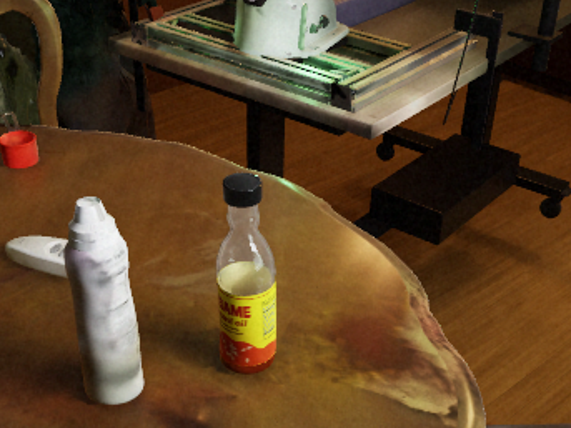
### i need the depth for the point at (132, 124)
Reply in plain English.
Roughly 228 centimeters.

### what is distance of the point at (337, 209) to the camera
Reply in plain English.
Maybe 264 centimeters.

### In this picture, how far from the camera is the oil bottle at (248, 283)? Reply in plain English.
I'd say 76 centimeters.

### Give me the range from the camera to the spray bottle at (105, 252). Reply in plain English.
Approximately 71 centimeters.

